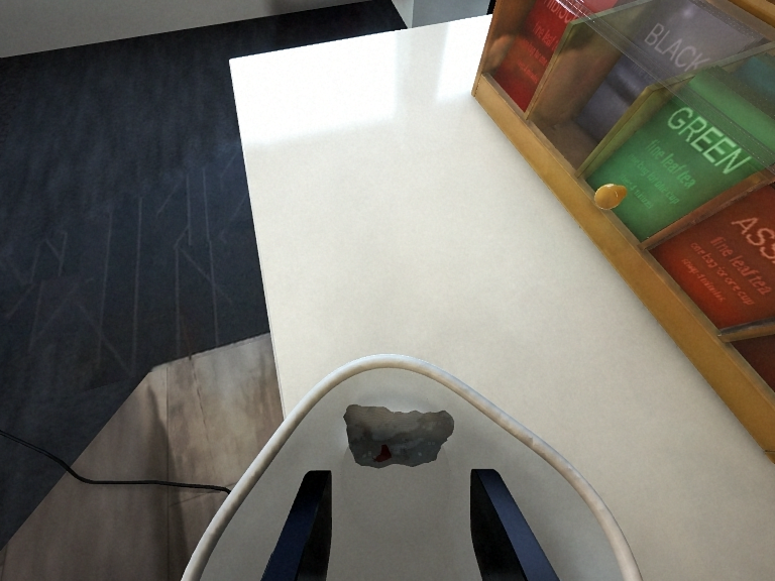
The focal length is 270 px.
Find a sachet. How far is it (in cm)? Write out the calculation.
Position in the image: (369, 446)
Opposite edges: (347, 435), (444, 442)
Size in pixels = sqrt((444 - 347)**2 + (442 - 435)**2) = 97 px
Physical size ~ 3.7 cm
Distance from the camera = focal length * physical size / size in pixels = 270 * 3.7 / 97 = 10.3 cm
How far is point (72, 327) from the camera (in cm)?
106.4
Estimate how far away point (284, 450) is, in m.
0.062
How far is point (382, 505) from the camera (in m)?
0.142
